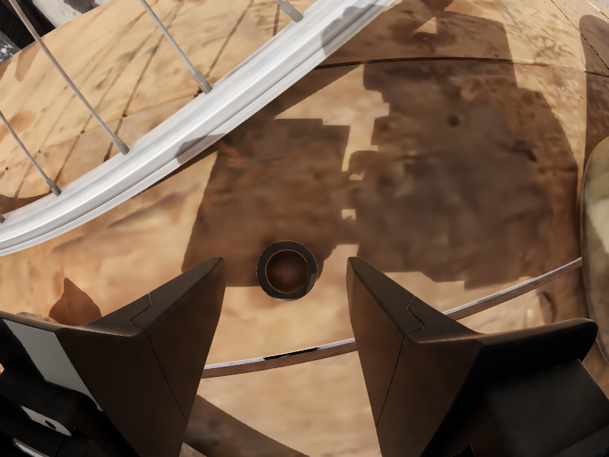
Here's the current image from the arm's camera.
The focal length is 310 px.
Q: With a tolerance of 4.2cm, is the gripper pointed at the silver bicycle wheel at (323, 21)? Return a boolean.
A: False
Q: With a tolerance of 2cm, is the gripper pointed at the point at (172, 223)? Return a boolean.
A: False
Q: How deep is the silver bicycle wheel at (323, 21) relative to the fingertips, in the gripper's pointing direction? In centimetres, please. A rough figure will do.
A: Around 3cm forward.
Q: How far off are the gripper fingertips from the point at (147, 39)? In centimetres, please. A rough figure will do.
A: Approximately 18cm.
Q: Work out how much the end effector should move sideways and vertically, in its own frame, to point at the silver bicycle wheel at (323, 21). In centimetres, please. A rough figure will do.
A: The gripper should go 1cm right and 9cm up.
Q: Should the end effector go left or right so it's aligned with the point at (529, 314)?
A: Right, that's it.
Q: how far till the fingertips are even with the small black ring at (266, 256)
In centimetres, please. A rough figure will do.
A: About 2cm along the axis.
